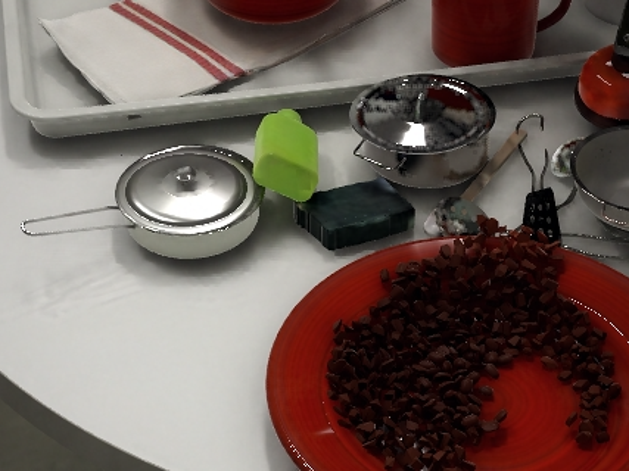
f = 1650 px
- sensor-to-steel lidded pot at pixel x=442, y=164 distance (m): 1.133
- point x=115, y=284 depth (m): 1.074
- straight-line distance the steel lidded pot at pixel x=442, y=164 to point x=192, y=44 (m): 0.248
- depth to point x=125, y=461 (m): 0.963
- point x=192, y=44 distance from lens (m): 1.270
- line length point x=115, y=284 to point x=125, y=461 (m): 0.151
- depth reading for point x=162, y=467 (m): 0.948
